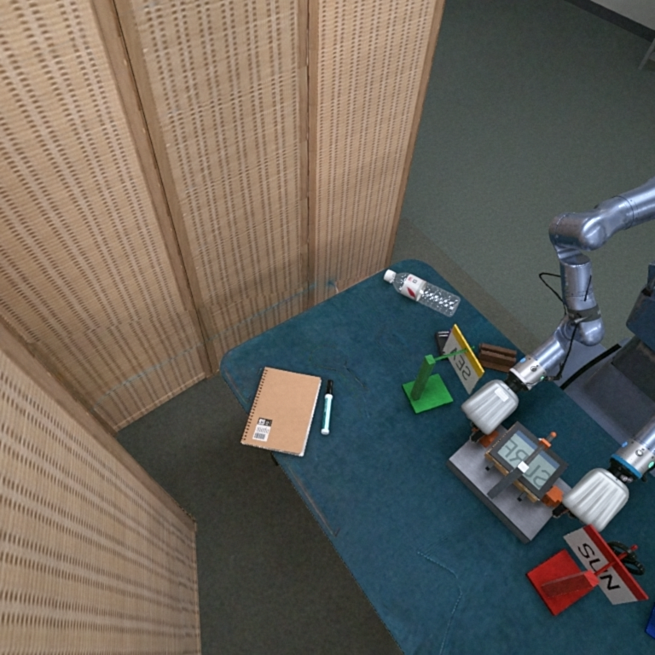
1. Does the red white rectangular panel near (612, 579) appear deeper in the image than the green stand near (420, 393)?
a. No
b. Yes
a. No
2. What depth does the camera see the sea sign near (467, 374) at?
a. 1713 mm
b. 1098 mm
b. 1098 mm
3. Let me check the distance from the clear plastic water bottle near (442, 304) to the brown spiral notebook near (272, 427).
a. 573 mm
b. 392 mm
a. 573 mm
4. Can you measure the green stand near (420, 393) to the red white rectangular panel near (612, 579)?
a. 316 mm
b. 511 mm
b. 511 mm
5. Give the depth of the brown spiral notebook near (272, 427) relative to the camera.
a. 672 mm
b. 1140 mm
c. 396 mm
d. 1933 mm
b. 1140 mm
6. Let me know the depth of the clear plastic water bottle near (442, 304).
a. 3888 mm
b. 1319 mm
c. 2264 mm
b. 1319 mm
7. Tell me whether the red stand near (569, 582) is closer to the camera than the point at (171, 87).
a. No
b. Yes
b. Yes
